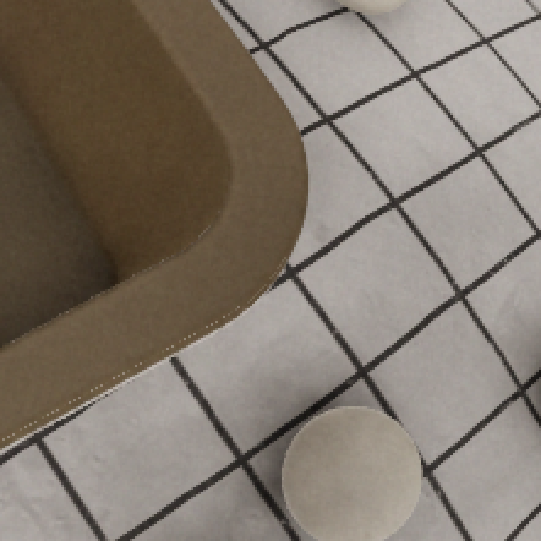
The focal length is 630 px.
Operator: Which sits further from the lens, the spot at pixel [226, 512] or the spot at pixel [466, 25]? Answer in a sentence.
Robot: Of the spot at pixel [466, 25] and the spot at pixel [226, 512], the more remote from the camera is the spot at pixel [466, 25].
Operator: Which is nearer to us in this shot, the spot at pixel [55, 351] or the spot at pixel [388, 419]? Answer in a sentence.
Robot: The nearer to the camera, of the spot at pixel [55, 351] and the spot at pixel [388, 419], is the spot at pixel [55, 351].
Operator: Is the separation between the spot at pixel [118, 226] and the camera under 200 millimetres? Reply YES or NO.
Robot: YES
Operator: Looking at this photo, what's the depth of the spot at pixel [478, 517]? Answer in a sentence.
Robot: Along the camera's viewing axis, the spot at pixel [478, 517] is 192 millimetres out.
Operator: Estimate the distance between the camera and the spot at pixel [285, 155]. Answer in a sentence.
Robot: In this image, the depth of the spot at pixel [285, 155] is roughly 113 millimetres.
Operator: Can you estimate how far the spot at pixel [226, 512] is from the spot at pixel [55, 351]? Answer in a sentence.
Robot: The straight-line distance between the spot at pixel [55, 351] and the spot at pixel [226, 512] is 104 millimetres.
